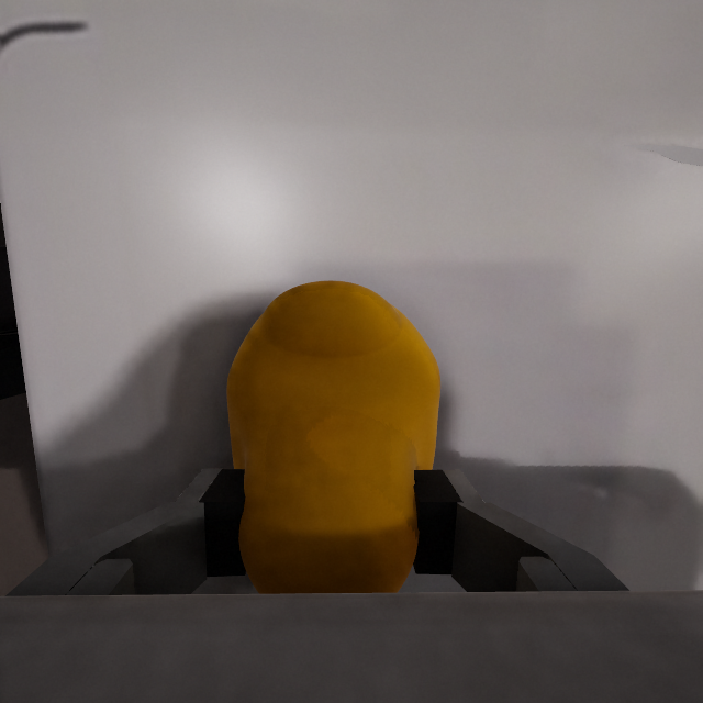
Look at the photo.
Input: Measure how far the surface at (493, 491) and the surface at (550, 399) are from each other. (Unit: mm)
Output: Approximately 43 mm
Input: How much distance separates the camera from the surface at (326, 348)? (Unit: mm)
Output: Approximately 79 mm
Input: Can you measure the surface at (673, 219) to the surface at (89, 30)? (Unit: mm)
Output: Approximately 206 mm
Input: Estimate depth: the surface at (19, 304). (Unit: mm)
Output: Approximately 114 mm
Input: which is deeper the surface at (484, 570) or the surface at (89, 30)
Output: The surface at (89, 30)
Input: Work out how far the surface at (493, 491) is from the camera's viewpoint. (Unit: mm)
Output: Approximately 130 mm
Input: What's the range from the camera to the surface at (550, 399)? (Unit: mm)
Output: Approximately 125 mm
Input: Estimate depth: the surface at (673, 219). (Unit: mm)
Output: Approximately 117 mm
